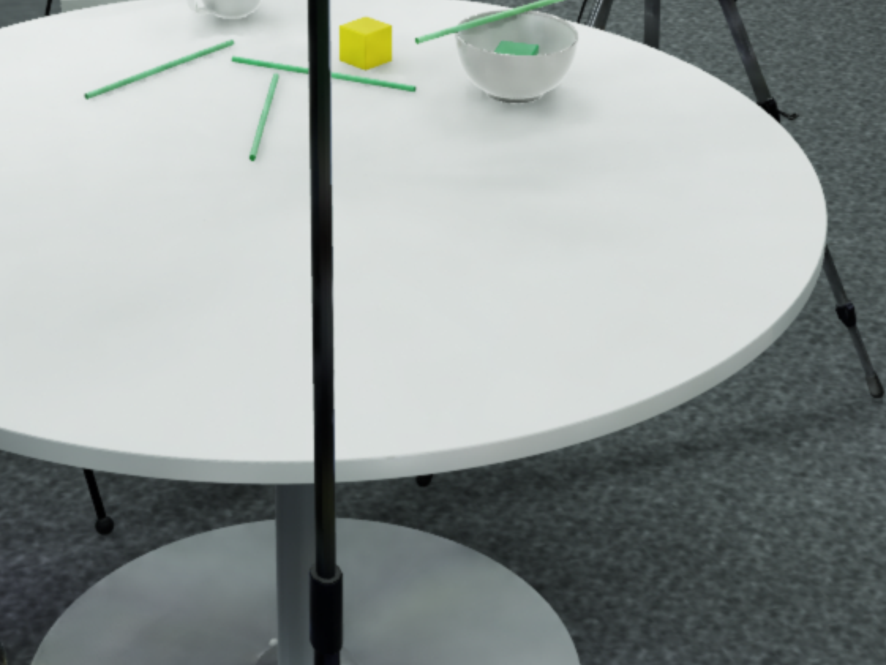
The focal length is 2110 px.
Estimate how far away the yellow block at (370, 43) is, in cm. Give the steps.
True span ≈ 6.7 cm
Opposite edges: (339, 43), (391, 43)
Span in pixels = 391 − 339 = 52 px
Distance = focal length × true span / span in pixels = 2110 × 6.7 / 52 = 271.9 cm
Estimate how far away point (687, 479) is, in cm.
320.4
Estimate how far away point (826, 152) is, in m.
4.302
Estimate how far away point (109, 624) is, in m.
2.816
